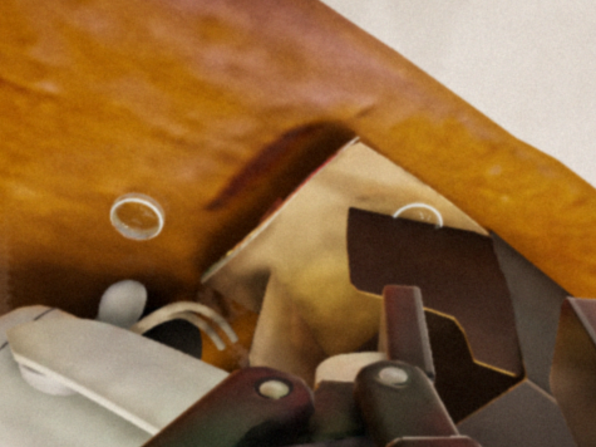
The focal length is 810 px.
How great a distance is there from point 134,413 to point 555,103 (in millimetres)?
150

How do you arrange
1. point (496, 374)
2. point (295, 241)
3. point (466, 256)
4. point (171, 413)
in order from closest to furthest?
point (171, 413)
point (466, 256)
point (295, 241)
point (496, 374)

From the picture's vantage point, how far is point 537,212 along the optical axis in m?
0.266

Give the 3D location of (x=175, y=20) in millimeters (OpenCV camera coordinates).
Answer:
(-35, -58, 231)

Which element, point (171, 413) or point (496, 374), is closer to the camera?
point (171, 413)

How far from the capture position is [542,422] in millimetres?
227

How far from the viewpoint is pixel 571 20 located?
0.223 m

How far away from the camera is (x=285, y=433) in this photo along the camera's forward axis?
0.114 m

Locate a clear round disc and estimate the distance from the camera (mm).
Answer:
(414, 211), 260 mm

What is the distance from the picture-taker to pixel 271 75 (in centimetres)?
24.0

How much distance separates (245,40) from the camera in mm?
233

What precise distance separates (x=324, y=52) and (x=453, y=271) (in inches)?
2.97

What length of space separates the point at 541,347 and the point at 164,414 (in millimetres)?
110

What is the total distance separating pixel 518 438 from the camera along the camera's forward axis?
231 millimetres

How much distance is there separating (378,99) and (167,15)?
0.066 m

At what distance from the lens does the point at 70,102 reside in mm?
249

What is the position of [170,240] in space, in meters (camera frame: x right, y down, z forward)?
(-0.045, 0.006, 0.281)

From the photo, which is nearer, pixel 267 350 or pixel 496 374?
pixel 267 350
